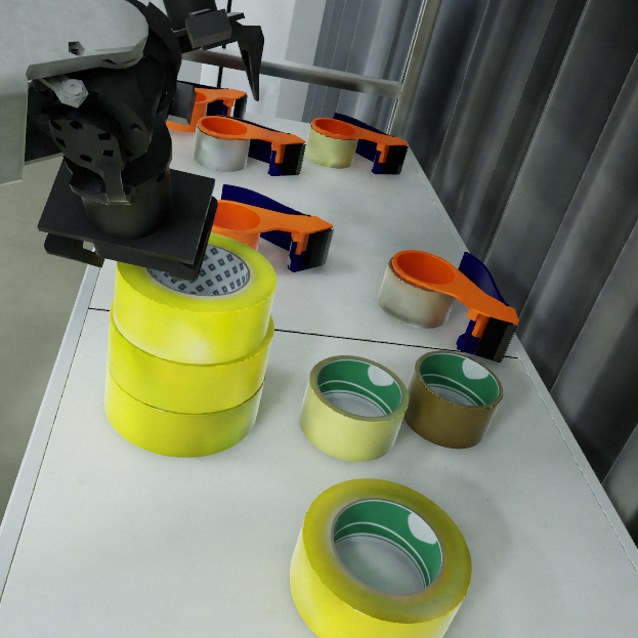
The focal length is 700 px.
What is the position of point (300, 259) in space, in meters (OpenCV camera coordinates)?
(-0.023, -0.074, 0.872)

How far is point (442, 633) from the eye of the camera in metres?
0.466

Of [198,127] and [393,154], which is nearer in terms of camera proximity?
[198,127]

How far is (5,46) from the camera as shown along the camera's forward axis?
293 millimetres

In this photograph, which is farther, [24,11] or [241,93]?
[241,93]

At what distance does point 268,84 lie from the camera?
1.651 metres

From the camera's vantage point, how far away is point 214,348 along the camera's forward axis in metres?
0.515

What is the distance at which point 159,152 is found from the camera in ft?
1.345

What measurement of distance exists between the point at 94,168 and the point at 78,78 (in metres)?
0.054

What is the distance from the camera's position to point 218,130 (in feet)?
3.603

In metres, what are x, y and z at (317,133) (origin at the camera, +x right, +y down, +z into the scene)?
(-0.002, -0.304, 1.145)

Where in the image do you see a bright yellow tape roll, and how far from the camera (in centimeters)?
(185, 435), 55.2 centimeters

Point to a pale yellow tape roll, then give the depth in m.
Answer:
(340,381), 0.659 m

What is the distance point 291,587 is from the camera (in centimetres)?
48.5

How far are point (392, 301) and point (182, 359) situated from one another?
348 millimetres

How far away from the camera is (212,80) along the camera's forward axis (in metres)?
1.635

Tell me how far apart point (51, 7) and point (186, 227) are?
0.180m

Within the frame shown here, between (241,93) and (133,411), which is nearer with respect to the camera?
(133,411)

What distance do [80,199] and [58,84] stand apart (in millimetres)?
160
